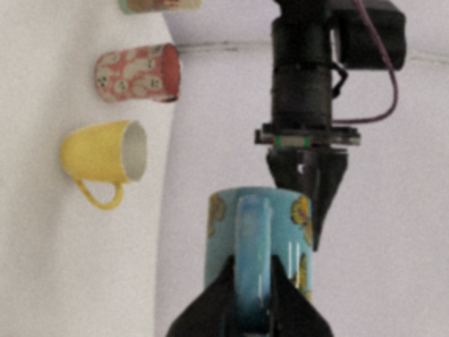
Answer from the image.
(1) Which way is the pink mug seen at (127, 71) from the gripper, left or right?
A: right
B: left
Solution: B: left
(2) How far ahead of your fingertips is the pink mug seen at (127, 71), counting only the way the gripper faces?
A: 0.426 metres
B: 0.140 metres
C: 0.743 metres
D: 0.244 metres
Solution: D: 0.244 metres
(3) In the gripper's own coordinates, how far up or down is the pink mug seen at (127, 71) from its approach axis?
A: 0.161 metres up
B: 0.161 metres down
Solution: A: 0.161 metres up
